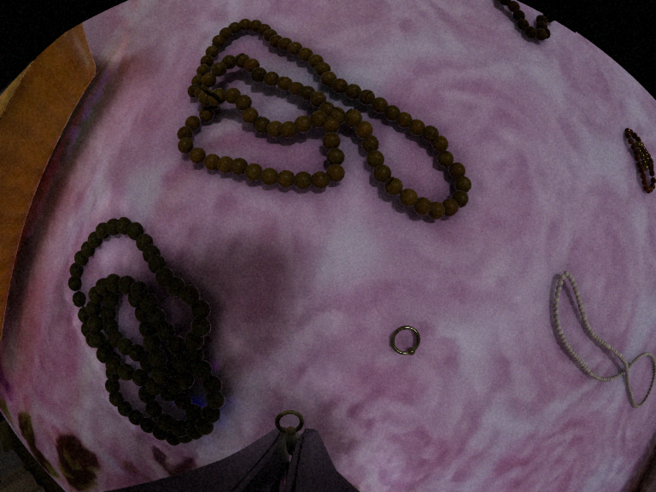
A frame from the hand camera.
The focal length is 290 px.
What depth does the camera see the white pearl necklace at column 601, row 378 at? About 102mm
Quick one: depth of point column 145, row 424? About 101mm
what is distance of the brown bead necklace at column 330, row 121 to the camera About 110mm
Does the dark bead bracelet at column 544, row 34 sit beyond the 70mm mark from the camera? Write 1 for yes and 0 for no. 1
